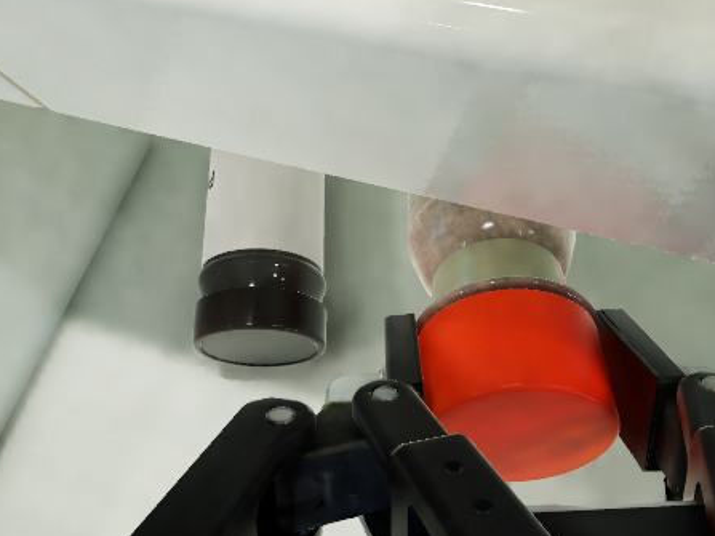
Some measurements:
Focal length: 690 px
<question>What's the 3D distance the point at (235, 276) to the point at (135, 376)?</question>
<answer>0.070 m</answer>
<question>Which object, the point at (135, 376) or the point at (615, 461), has more distance to the camera?</question>
<answer>The point at (135, 376)</answer>
<question>What's the z-distance of the point at (235, 276) from the camera?</question>
<answer>0.223 m</answer>
<question>Find the depth of the point at (439, 287).</question>
<answer>0.169 m</answer>
<question>For this image, determine the depth of the point at (149, 4).</question>
<answer>0.095 m</answer>
